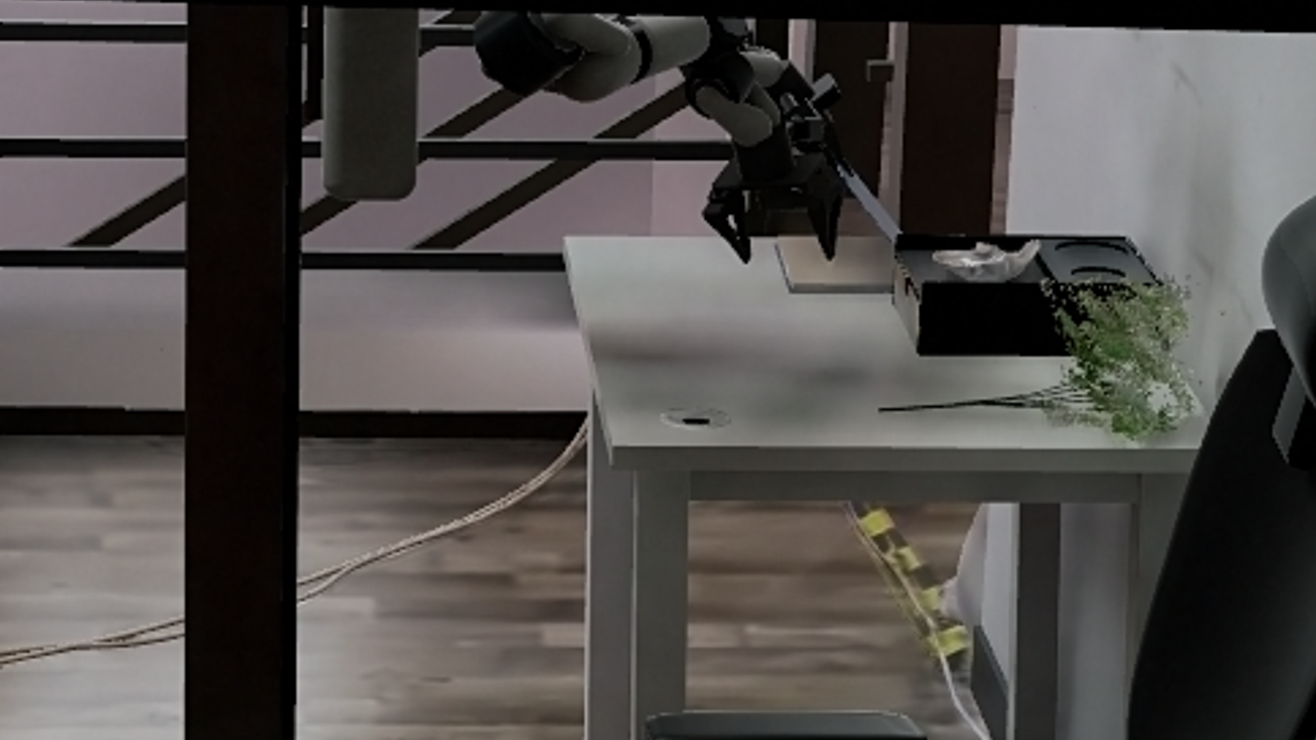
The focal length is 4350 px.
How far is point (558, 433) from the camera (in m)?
6.696
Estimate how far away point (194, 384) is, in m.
4.387
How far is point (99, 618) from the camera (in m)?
5.824
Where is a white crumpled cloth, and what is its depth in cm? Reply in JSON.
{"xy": [1007, 265], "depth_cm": 454.8}
